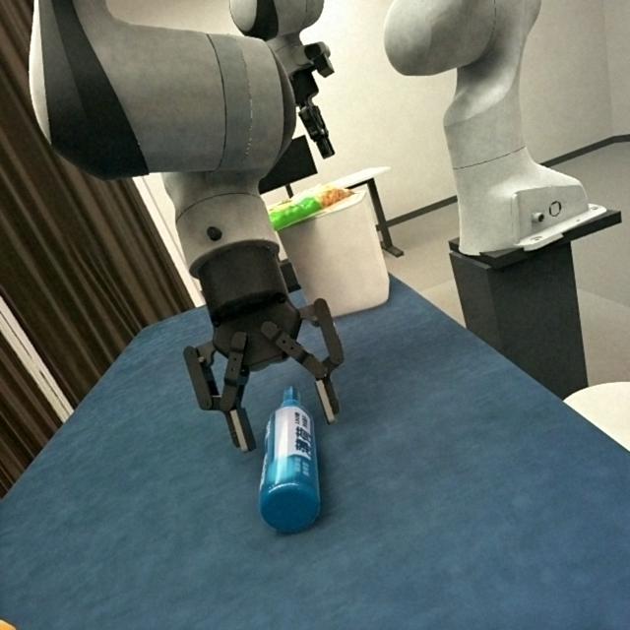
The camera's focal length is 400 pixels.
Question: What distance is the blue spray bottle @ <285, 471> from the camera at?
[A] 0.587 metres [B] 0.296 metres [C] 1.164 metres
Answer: [B]

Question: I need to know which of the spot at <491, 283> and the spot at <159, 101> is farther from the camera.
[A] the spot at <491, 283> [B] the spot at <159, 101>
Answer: [A]

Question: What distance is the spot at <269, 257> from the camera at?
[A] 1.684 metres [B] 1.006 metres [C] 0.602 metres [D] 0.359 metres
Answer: [D]

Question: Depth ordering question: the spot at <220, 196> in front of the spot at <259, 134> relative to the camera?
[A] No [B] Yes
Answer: [A]

